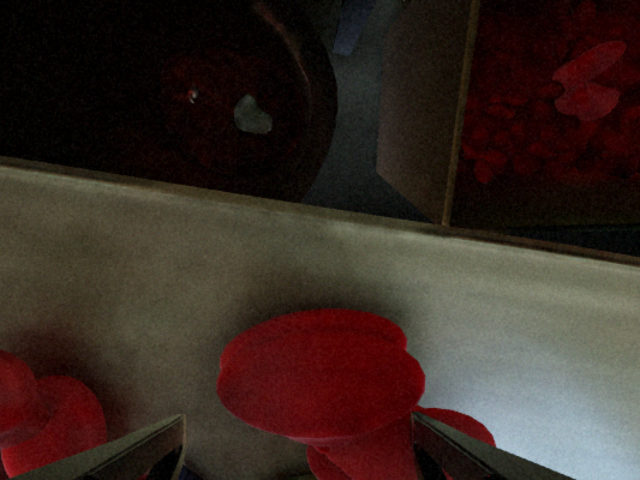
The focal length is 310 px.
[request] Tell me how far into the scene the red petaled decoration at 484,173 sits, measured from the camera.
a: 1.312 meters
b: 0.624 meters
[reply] b
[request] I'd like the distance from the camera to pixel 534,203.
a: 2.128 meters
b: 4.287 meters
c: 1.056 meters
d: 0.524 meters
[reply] d
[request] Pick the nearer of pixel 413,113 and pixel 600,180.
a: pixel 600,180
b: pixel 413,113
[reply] b
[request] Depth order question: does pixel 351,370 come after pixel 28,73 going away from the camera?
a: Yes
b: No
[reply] b
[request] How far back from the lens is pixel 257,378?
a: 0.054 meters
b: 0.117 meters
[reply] b
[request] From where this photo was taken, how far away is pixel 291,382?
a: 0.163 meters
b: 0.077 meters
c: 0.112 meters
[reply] c
